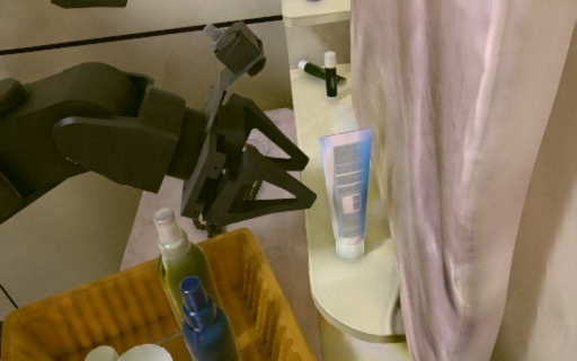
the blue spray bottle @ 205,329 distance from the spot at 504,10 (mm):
338
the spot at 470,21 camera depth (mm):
212
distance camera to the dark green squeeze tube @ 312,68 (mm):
761
